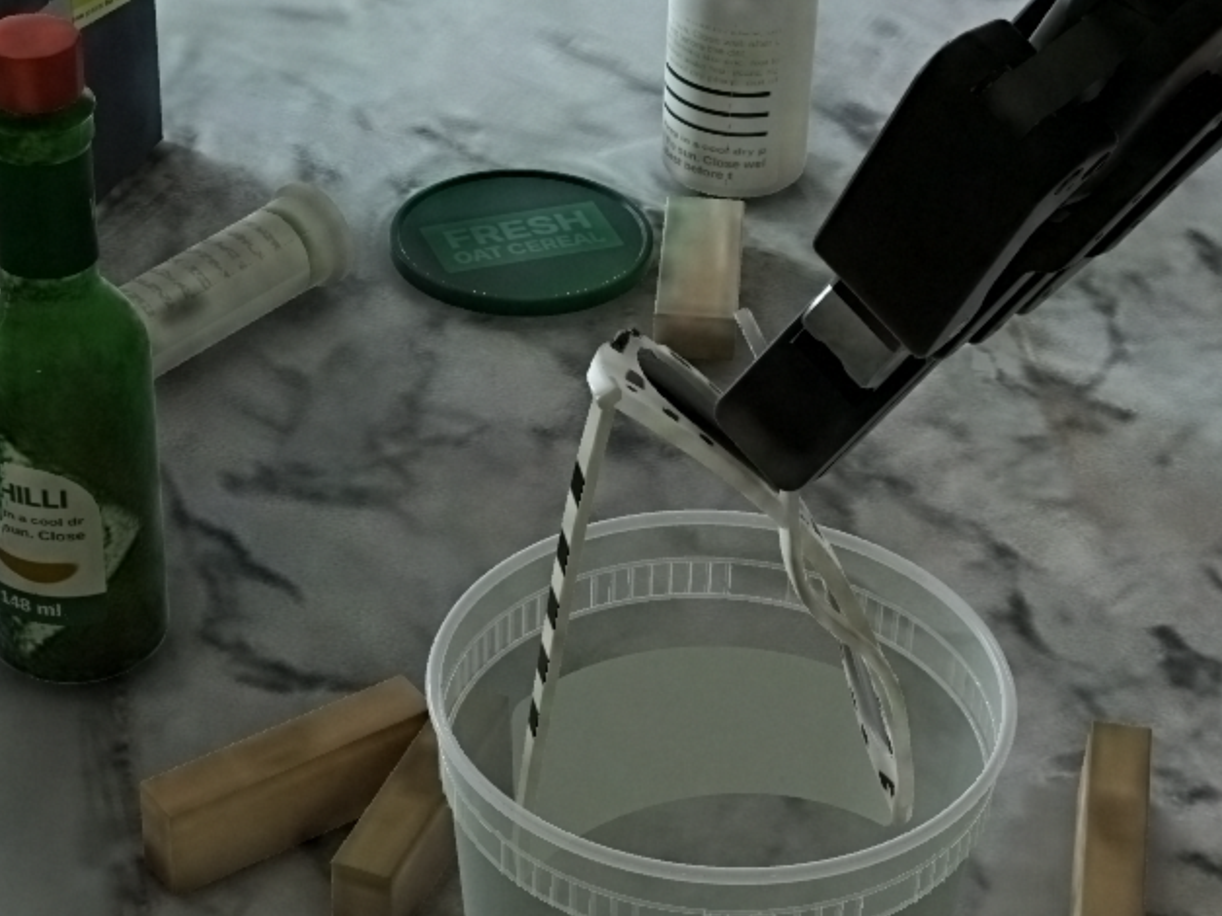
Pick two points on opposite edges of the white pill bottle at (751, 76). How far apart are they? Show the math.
Physical span ~ 4.9 cm
Edges: (664, 72), (812, 80)
Span in pixels = sqrt((812 - 664)**2 + (80 - 72)**2) = 148 px
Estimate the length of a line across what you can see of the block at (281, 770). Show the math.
Physical span ~ 2.9 cm
Edges: (265, 731), (309, 837)
Span in pixels = sqrt((309 - 265)**2 + (837 - 731)**2) = 115 px
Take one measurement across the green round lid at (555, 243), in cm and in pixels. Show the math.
Physical span ~ 8.4 cm
Edges: (390, 243), (652, 243)
Span in pixels = 652 - 390 = 262 px
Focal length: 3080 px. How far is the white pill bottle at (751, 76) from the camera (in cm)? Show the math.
Depth = focal length * physical span / span in pixels = 3080 * 4.9 / 148 = 102.0 cm
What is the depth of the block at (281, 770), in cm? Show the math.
Depth = focal length * physical span / span in pixels = 3080 * 2.9 / 115 = 77.7 cm
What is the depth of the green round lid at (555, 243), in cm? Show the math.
Depth = focal length * physical span / span in pixels = 3080 * 8.4 / 262 = 98.7 cm
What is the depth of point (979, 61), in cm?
46.2
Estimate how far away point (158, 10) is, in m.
1.123
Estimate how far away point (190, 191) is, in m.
1.016
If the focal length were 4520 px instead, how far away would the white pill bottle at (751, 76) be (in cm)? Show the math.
Depth = focal length * physical span / span in pixels = 4520 * 4.9 / 148 = 149.6 cm
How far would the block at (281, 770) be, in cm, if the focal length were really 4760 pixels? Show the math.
Depth = focal length * physical span / span in pixels = 4760 * 2.9 / 115 = 120.0 cm
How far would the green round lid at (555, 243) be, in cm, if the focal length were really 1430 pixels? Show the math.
Depth = focal length * physical span / span in pixels = 1430 * 8.4 / 262 = 45.8 cm
